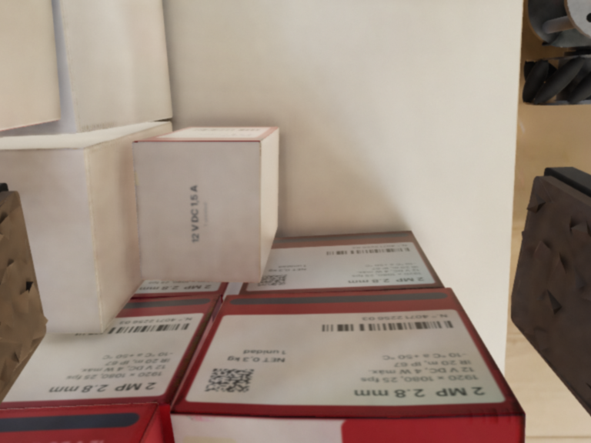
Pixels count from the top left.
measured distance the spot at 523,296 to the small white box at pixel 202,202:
16 centimeters
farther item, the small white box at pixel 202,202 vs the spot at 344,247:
the spot at 344,247
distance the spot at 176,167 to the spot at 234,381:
10 centimeters
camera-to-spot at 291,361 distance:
18 centimeters
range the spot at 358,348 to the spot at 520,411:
6 centimeters
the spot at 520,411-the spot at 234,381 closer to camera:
the spot at 520,411
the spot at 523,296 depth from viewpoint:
8 centimeters
